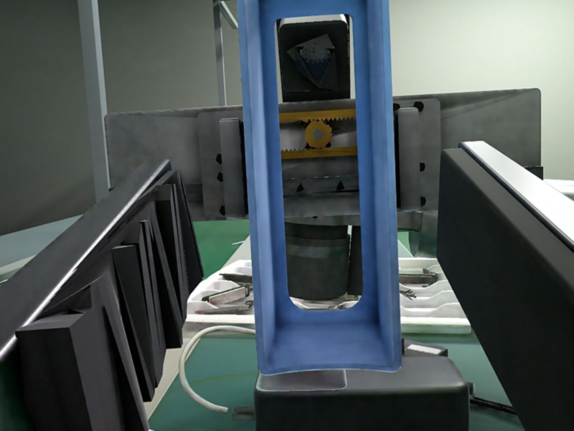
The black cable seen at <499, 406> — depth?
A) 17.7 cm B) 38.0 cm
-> B
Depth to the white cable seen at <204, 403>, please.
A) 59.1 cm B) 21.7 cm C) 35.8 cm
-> C
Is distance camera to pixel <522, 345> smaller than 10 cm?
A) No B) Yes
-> B
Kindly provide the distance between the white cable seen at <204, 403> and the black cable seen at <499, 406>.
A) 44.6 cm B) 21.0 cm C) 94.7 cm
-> B
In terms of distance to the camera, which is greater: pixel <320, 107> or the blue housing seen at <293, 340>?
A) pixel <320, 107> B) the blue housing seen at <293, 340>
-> A
